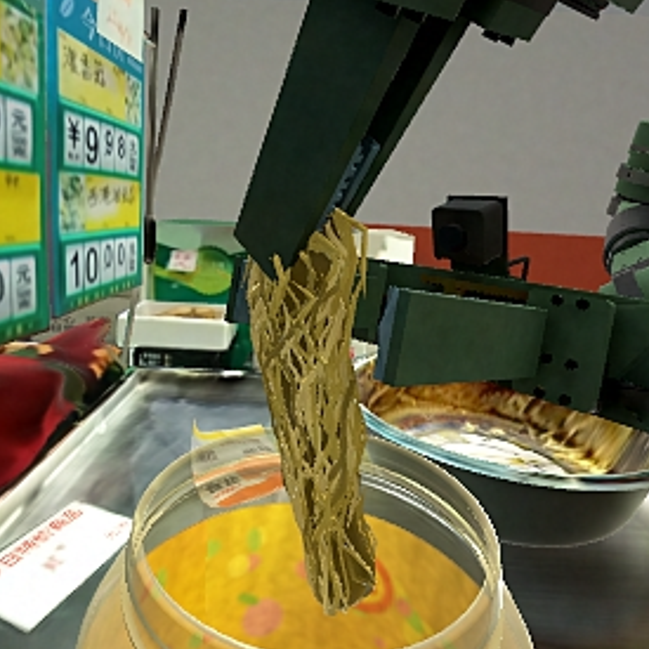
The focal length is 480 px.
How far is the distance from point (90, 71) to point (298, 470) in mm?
540

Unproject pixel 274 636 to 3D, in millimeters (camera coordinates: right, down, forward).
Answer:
(-26, 154, 262)

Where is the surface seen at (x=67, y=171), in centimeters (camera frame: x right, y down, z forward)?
(-27.6, -16.7, 47.9)

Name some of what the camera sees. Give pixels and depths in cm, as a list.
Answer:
- white price card [31,574]: 43.1 cm

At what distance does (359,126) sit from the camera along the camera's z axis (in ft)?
0.330

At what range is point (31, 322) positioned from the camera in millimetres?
454

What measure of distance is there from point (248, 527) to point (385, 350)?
0.158 m

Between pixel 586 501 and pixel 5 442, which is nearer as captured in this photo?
pixel 586 501

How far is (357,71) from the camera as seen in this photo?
9.3cm

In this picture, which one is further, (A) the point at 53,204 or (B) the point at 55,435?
(B) the point at 55,435

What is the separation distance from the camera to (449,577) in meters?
0.218

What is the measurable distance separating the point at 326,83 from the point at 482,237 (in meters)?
0.112

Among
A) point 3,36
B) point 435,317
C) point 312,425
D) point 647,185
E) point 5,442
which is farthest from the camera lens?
point 647,185

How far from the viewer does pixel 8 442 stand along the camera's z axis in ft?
1.655

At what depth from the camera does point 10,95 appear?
1.256 ft

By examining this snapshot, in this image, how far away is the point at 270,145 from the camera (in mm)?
118

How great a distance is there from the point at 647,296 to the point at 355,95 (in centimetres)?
29.7

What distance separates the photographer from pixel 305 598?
258 millimetres
